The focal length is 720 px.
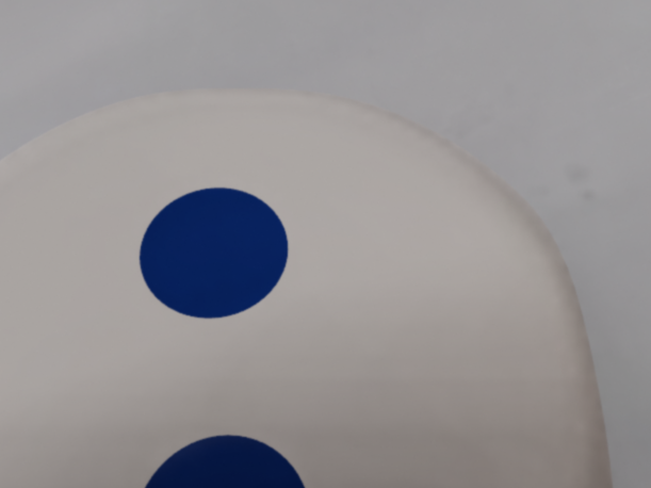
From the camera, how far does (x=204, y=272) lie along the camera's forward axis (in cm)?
8.0

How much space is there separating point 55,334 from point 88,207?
1.6 cm

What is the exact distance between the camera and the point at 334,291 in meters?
0.079

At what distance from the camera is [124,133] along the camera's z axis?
89 mm

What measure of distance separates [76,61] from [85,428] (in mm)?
229

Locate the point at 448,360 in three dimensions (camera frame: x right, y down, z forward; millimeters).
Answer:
(13, 12, 75)

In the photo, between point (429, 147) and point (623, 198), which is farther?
point (623, 198)

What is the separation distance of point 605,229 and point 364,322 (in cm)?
16.0

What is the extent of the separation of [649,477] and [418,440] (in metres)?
0.148

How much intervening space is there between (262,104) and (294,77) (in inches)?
6.55

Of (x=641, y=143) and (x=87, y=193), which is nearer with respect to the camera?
(x=87, y=193)

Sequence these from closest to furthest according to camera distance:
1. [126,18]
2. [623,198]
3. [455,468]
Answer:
[455,468] → [623,198] → [126,18]

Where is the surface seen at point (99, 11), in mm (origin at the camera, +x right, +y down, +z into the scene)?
(-87, -89, 278)

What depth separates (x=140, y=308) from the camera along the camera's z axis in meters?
0.078

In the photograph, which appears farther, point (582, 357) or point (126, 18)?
point (126, 18)

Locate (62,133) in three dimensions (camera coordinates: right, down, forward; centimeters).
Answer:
(-3.2, -1.4, 8.9)

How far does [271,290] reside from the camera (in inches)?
3.11

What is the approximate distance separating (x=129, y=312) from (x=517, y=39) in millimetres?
201

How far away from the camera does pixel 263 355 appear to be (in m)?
0.075

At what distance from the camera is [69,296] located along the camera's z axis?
0.078m

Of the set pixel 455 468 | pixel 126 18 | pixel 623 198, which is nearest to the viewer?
pixel 455 468

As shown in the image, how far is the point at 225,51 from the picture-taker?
0.261 metres

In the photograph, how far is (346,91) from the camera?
247 millimetres
